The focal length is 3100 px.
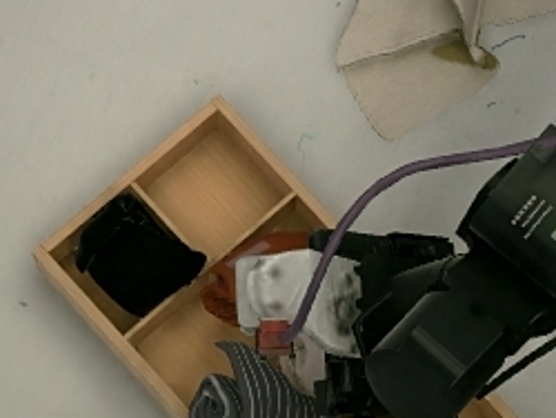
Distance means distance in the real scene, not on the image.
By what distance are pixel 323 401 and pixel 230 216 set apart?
0.858 ft

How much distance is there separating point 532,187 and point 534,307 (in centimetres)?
7.2

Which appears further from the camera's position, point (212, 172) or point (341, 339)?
point (212, 172)

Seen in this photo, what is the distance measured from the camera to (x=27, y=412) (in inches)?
77.88

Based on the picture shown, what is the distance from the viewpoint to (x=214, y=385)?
6.227 feet

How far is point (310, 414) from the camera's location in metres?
1.929

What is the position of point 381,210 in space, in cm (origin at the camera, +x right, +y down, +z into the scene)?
(6.7, 0.1, 202.0)

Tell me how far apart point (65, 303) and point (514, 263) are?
0.418 metres

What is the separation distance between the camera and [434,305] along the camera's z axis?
5.547ft

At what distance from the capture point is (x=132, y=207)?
1965 millimetres

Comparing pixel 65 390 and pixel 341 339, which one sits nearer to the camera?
pixel 341 339

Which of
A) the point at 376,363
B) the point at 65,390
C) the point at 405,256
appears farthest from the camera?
the point at 65,390

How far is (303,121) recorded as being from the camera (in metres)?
2.031

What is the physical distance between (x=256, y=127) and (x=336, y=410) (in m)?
0.308

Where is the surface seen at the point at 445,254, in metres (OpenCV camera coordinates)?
(0.100, 0.027, 1.845)

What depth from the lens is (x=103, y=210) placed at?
1.971m

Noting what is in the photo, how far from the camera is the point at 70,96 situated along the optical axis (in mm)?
2027
